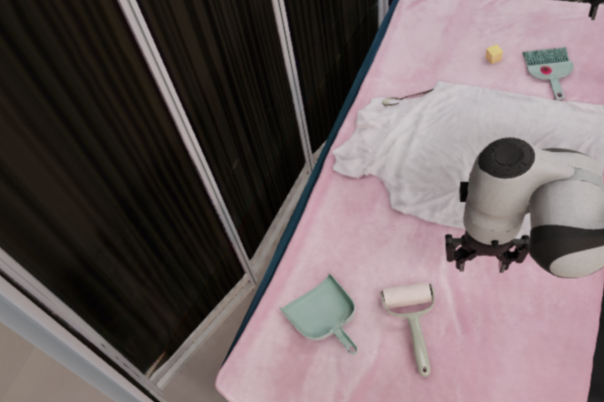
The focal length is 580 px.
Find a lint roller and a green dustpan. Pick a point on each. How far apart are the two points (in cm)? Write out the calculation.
Lint roller: at (403, 294), depth ~ 126.1 cm
Green dustpan: at (319, 306), depth ~ 132.6 cm
Offset across the image ~ 17.9 cm
Depth offset = 132.6 - 126.1 = 6.5 cm
Total distance = sqrt(offset across the image**2 + depth offset**2) = sqrt(17.9**2 + 6.5**2) = 19.0 cm
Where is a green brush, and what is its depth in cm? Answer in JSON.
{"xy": [546, 60], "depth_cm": 158.6}
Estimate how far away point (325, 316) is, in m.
1.311
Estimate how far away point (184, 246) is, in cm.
169.3
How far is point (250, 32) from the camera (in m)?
1.599
